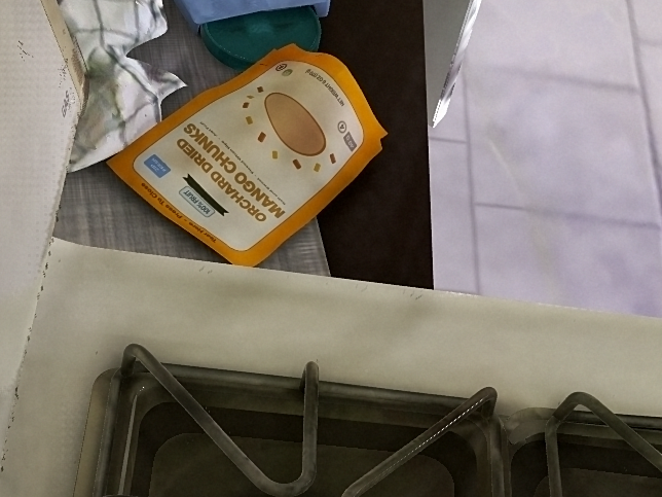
<question>Please tell me the depth of the spot at pixel column 432, row 76 as seen from the camera. Answer in a sentence.</question>
<answer>The spot at pixel column 432, row 76 sits about 221 centimetres away.</answer>
<question>What distance is the spot at pixel column 279, row 218 from the camera at? Tell me briefly.</question>
<answer>Looks like 110 centimetres.</answer>
<question>How far does the camera sit from the orange packet at column 287, row 171? Tell me briefly.</question>
<answer>112 centimetres from the camera.</answer>
<question>The spot at pixel column 271, row 252 or the grate at column 566, row 414, farther from camera? Tell me briefly.</question>
<answer>Probably the spot at pixel column 271, row 252.</answer>
